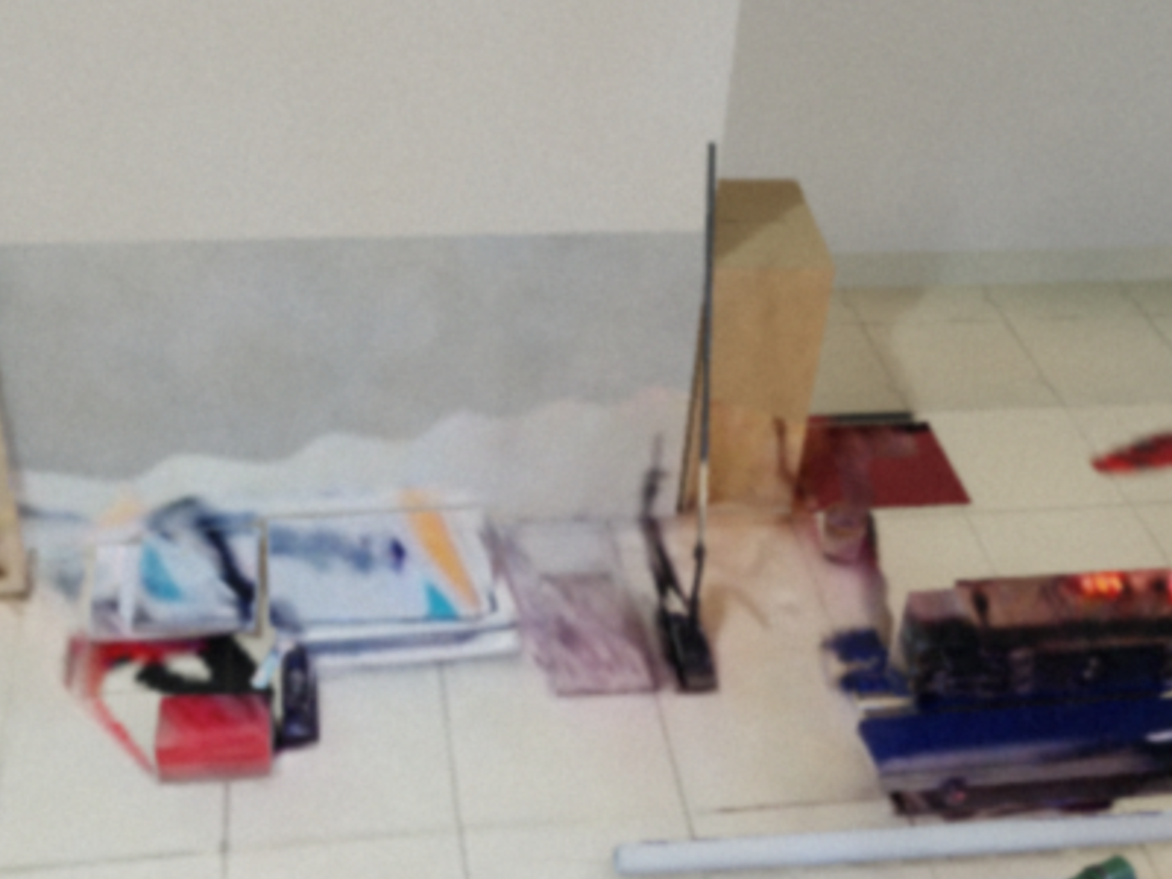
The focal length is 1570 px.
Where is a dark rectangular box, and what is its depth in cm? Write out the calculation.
Location: (974, 660)
Opposite edges: (1035, 574), (1054, 805)
Apparent span = sqrt((1054 - 1035)^2 + (805 - 574)^2) = 232 px
Real span ≈ 43.4 cm
Distance = focal length * real span / apparent span = 1570 * 43.4 / 232 = 293.7 cm
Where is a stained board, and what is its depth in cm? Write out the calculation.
Location: (622, 646)
Opposite edges: (549, 641), (664, 623)
Apparent span = sqrt((664 - 549)^2 + (641 - 623)^2) = 116 px
Real span ≈ 24.0 cm
Distance = focal length * real span / apparent span = 1570 * 24.0 / 116 = 324.8 cm
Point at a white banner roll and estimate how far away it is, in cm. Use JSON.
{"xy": [1144, 830], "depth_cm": 281.8}
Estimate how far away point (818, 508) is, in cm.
352.6
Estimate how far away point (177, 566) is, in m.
3.147
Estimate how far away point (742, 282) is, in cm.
310.9
